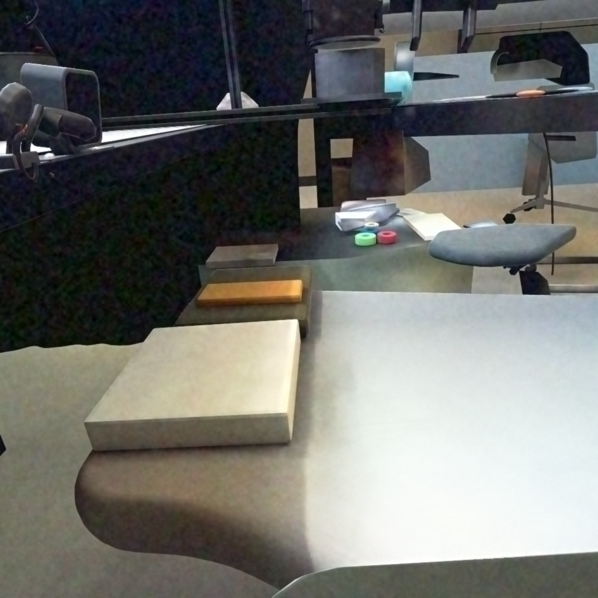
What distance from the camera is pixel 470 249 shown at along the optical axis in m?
0.595

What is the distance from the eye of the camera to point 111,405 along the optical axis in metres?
0.364

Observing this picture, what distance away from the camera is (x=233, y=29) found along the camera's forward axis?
78.3 cm

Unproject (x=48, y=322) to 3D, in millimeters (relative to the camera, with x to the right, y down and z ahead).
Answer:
(-612, 58, 1106)

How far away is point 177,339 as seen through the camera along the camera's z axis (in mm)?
462

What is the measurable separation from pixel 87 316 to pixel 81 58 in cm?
56.5

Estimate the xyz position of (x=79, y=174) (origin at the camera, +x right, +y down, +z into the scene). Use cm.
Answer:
(-13.7, -7.7, 28.1)

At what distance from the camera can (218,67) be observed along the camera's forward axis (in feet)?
2.767

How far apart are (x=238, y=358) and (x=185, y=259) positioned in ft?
1.728

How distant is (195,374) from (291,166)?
2.043 ft

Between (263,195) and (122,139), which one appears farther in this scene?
(263,195)

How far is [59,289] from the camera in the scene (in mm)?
1080

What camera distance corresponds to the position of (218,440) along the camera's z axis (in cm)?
34.8

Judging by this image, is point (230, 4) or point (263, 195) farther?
point (263, 195)

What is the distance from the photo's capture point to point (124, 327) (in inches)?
43.26

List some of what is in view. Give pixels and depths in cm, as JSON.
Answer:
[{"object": "orange rectangular block", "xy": [291, 296], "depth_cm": 52.0}, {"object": "white box", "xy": [192, 387], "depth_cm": 37.8}, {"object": "grey box", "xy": [236, 259], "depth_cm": 75.0}]

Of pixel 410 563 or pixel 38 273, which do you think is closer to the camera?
pixel 410 563

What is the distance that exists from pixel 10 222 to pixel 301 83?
764 mm
